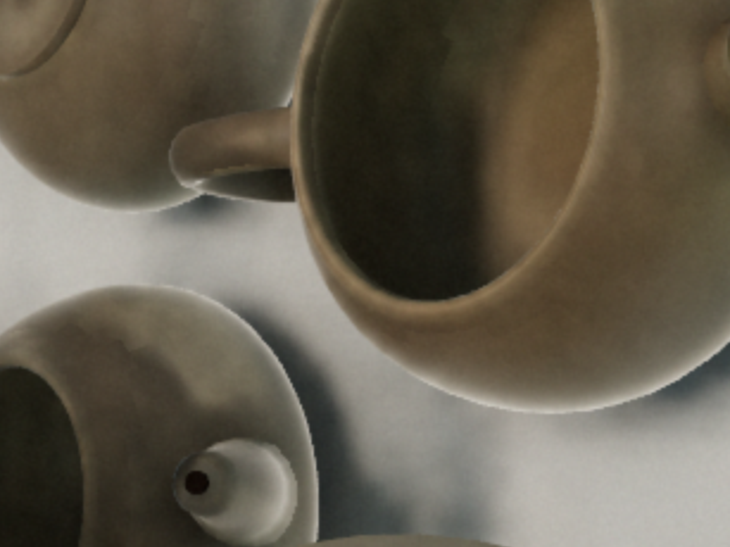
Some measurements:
Query: Report the depth value at the surface at (67, 60).
Result: 11.8 inches
Query: What is the depth value of the surface at (129, 288)?
Result: 12.1 inches
Query: Say which is more distant from the camera: the surface at (621, 48) or the surface at (131, 70).
Result: the surface at (131, 70)
Query: Determine the distance from the surface at (129, 288) to the surface at (131, 70).
Result: 1.5 inches
Query: Is the surface at (115, 493) nearer to the camera than the surface at (716, 110), or the other way round?
Result: the surface at (716, 110)
